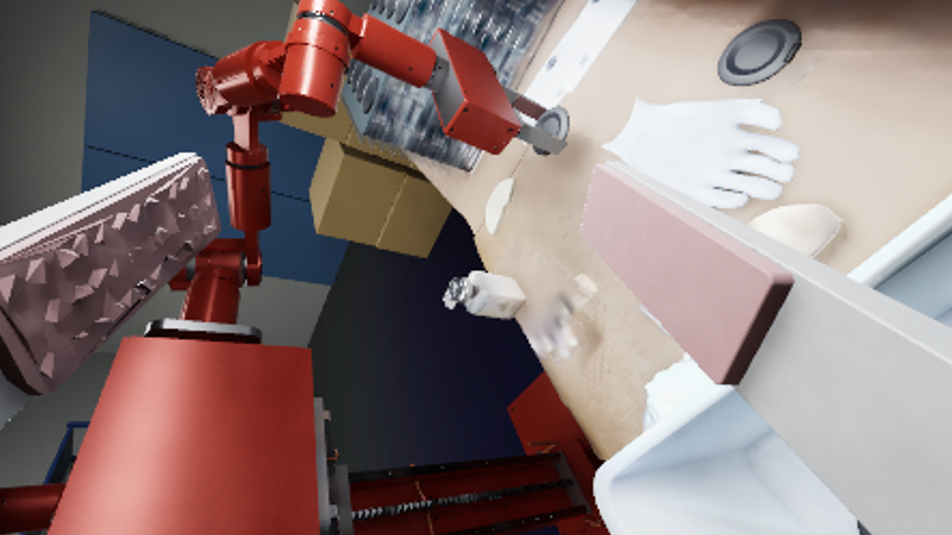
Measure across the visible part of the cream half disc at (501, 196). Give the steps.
Physical size ≈ 9.5 cm
Endpoints: (488, 228), (509, 178)
Apparent size = √((509 − 488)² + (228 − 178)²) = 54 px
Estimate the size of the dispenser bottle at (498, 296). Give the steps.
Physical size ≈ 12.0 cm
Endpoints: (449, 287), (526, 302)
Apparent size = √((526 − 449)² + (302 − 287)²) = 78 px
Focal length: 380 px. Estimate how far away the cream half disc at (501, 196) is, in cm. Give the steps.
Distance from the camera = focal length × physical size ÷ apparent size = 380 × 9.5 ÷ 54 = 66.9 cm
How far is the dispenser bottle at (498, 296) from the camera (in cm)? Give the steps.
Distance from the camera = focal length × physical size ÷ apparent size = 380 × 12.0 ÷ 78 = 58.5 cm
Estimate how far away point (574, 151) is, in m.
0.564
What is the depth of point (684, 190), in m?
0.413
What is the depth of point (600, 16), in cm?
57.1
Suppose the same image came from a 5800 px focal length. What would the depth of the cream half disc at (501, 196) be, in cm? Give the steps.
Distance from the camera = focal length × physical size ÷ apparent size = 5800 × 9.5 ÷ 54 = 1020.4 cm
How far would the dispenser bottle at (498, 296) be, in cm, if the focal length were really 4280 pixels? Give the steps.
Distance from the camera = focal length × physical size ÷ apparent size = 4280 × 12.0 ÷ 78 = 658.5 cm
